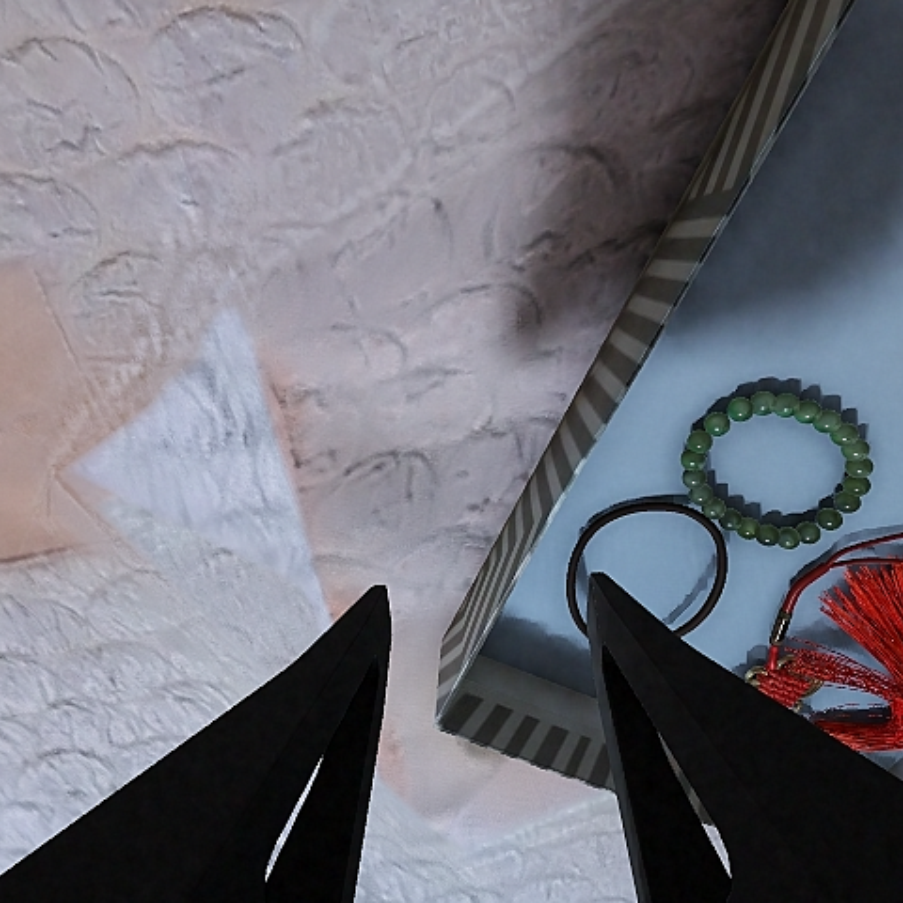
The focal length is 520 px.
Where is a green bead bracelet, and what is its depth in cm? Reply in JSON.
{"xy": [774, 537], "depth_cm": 18.2}
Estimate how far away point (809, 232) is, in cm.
15.4
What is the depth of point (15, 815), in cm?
24.4
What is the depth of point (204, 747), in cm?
6.0
